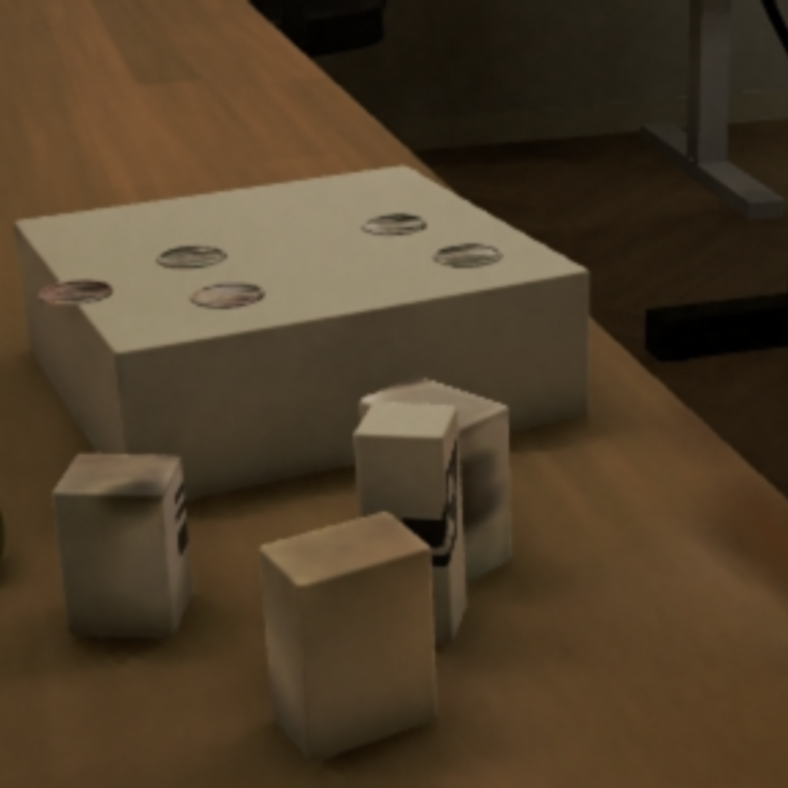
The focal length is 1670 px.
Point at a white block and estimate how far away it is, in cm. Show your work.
Location: (378, 677)
Endpoints: (342, 522), (361, 746)
Size in pixels = √((361 - 342)² + (746 - 522)²) = 225 px
Actual size ≈ 5.5 cm
Distance from the camera = focal length × actual size / size in pixels = 1670 × 5.5 / 225 = 40.8 cm
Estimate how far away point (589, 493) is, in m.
0.541
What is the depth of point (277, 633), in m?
0.408
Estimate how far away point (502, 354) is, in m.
0.574
